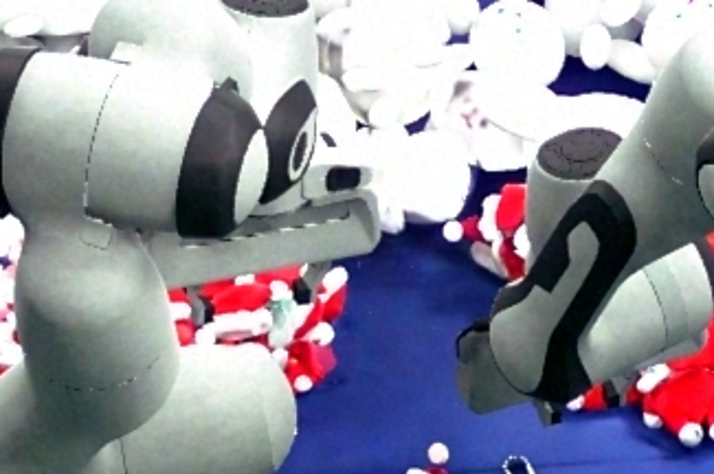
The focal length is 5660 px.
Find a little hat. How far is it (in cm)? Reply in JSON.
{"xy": [249, 303], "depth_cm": 463.0}
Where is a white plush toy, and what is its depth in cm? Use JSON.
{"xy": [370, 55], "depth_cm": 479.5}
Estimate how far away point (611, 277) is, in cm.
410.8
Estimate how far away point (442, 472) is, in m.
4.586
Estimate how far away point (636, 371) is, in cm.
447.1
